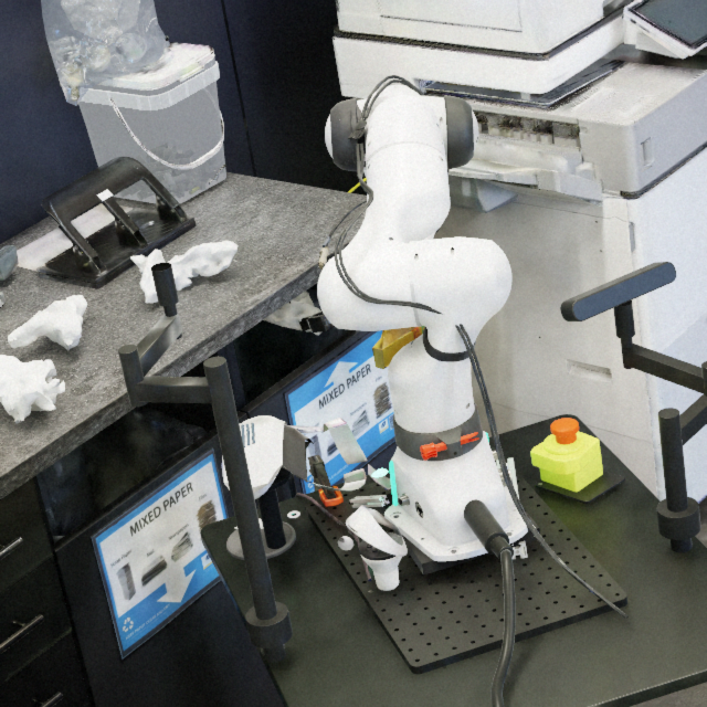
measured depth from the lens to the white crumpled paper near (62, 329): 11 ft
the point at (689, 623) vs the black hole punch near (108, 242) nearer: The point at (689, 623)
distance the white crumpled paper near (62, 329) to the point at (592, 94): 4 ft
